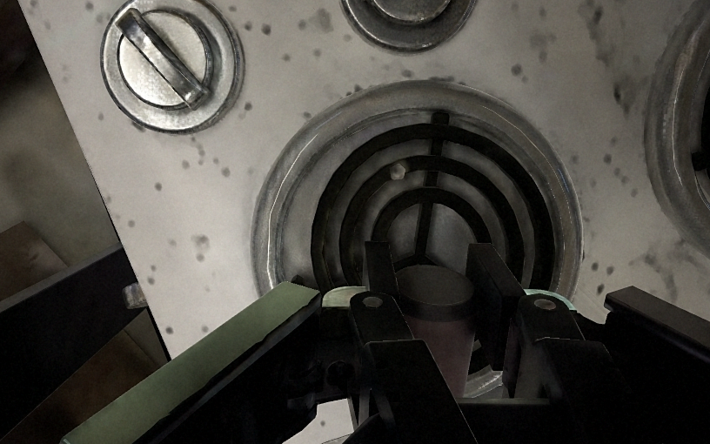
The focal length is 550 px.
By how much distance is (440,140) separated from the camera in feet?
0.685

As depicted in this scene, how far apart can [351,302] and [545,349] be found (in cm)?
4.2

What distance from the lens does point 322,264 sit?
20.9 centimetres

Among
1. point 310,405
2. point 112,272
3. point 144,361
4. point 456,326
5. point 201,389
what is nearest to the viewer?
point 201,389

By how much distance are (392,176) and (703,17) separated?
12.9 cm

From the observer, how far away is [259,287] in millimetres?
219

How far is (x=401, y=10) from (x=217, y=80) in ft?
0.241

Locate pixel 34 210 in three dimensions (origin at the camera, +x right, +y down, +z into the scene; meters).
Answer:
(-0.455, -0.017, 0.777)

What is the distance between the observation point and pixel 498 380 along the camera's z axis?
22.7 centimetres

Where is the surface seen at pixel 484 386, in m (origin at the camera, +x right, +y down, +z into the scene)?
(0.054, 0.068, 0.227)

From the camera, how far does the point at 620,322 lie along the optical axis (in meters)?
0.120

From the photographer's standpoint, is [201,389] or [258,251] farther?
[258,251]

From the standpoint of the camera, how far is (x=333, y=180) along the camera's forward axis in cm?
20.4

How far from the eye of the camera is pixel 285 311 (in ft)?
0.362

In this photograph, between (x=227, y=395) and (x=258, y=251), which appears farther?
(x=258, y=251)

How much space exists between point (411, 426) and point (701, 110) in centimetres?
20.0

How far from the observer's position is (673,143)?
21.4 centimetres
